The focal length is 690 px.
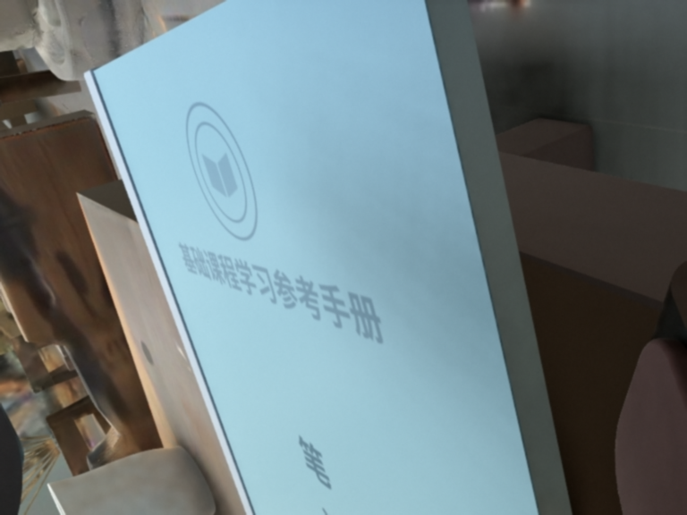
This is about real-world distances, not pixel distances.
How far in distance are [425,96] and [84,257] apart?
93.6 centimetres

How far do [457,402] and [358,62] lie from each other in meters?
0.069

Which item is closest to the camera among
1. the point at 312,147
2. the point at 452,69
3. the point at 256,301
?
the point at 452,69

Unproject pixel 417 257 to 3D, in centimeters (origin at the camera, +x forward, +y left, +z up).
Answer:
(13.1, -1.4, 0.0)

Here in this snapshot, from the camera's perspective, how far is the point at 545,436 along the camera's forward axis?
129mm

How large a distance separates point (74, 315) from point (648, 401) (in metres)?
0.995

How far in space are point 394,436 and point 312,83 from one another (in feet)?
0.286

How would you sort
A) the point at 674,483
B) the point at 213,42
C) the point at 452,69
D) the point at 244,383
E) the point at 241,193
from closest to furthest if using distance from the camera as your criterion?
the point at 674,483
the point at 452,69
the point at 213,42
the point at 241,193
the point at 244,383

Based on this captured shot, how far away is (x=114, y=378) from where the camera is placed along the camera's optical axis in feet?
3.445

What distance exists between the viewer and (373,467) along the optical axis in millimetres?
187

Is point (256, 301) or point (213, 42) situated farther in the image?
point (256, 301)

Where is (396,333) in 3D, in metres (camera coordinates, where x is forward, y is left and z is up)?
(0.149, -0.012, -0.017)

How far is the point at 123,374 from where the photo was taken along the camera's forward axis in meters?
1.052

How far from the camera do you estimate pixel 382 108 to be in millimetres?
122

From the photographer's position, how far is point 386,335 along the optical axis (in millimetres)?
153

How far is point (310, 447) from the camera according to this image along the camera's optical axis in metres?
0.224

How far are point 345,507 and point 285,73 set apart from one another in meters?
0.140

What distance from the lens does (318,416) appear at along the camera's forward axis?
0.207 metres

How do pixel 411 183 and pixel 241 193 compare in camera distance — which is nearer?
pixel 411 183

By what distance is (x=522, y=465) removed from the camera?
0.420 ft

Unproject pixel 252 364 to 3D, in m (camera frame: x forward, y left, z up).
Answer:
(0.242, 0.032, -0.038)

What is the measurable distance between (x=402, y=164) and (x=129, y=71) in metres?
0.143

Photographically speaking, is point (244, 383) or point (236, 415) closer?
point (244, 383)
